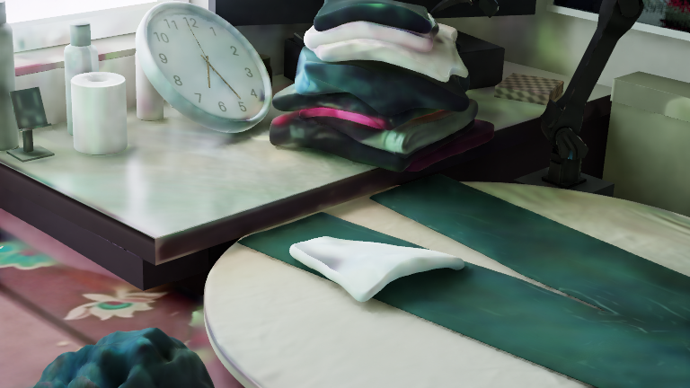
[request] Find the distance between the folded pale pink garment seen at [349, 31] and the camera.
[reply] 210 centimeters
[request] Tell me the actual length of the white paper roll.
[reply] 16 centimeters
[request] Okay, the white paper roll versus the dark green trousers seen at [536, 322]: which one's closer to the camera?
[reply] the dark green trousers
[request] What's the distance between the folded pale pink garment seen at [349, 31] and the folded dark green cloth seen at [397, 13]?
[reply] 9 centimeters
